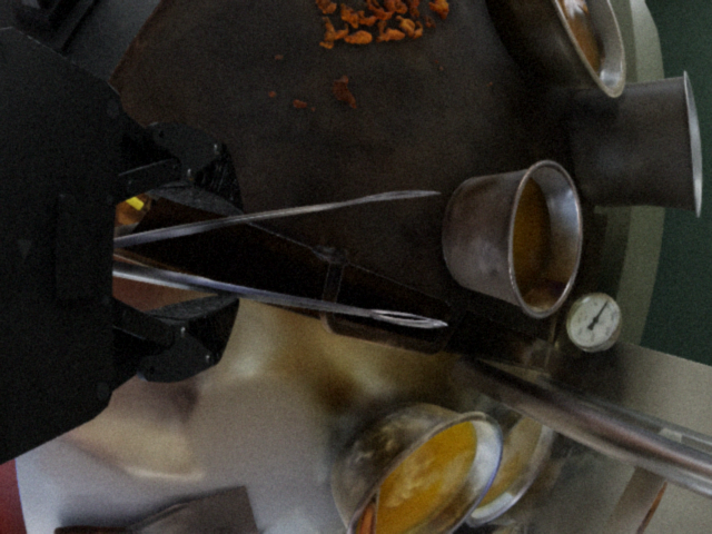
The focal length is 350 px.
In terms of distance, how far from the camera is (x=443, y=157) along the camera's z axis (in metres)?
0.345

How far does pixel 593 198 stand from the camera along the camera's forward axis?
50.5cm

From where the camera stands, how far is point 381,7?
11.13 inches

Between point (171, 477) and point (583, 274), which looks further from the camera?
point (583, 274)

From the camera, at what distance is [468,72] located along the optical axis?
0.350m

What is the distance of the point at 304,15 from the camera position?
24.8cm

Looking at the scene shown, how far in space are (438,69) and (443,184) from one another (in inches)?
5.10

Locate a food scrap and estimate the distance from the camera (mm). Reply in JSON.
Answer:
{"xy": [340, 94], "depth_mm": 273}

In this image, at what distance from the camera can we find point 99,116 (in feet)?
0.192

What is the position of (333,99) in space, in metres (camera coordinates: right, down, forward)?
(-0.020, -0.145, 0.276)

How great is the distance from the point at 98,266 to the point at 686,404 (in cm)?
81.9

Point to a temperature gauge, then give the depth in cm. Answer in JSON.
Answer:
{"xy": [599, 332], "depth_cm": 42.1}

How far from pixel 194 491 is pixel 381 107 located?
42.7 cm

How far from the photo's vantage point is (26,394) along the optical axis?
4.1 centimetres

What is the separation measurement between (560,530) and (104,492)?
2.731ft

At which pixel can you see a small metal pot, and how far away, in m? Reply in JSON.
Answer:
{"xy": [498, 238], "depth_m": 0.284}

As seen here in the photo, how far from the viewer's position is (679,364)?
0.452 meters

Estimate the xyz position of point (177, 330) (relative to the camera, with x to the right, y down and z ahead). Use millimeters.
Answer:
(-68, 24, 118)

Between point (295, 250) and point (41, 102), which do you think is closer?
point (41, 102)

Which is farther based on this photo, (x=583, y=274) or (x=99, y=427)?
(x=583, y=274)

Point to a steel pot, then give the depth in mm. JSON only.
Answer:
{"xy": [636, 165], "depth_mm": 392}
